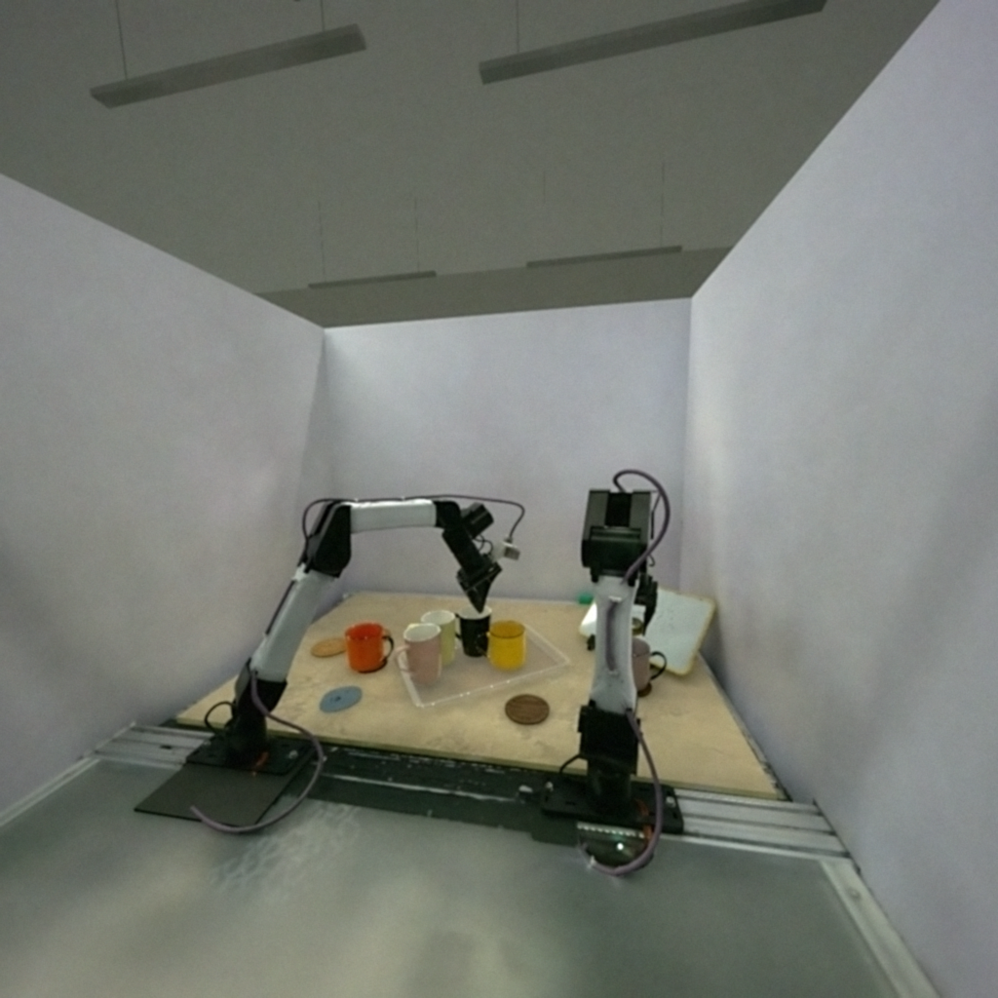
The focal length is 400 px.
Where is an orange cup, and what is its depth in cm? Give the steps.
Pixel: (359, 649)
Opposite edges: (346, 649), (394, 643)
Size in the image = √((394 - 346)² + (649 - 643)²) = 48 px
Real size ≈ 11.5 cm
Depth = focal length · real size / size in the image = 400 · 11.5 / 48 = 95.8 cm
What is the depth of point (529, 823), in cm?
56.7
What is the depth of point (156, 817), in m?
0.589
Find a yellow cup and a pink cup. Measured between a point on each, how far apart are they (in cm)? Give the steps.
Yellow cup: pixel (501, 632), depth ≈ 102.7 cm
Pink cup: pixel (420, 663), depth ≈ 88.3 cm
Difference in the image plane ≈ 18.0 cm
Depth difference = 102.7 - 88.3 = 14.4 cm
Total distance = √(difference in the image plane² + depth difference²) = √(18.0² + 14.4²) = 23.1 cm
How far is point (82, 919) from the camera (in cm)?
46.1
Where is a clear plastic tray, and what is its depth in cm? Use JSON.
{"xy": [476, 677], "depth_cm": 93.0}
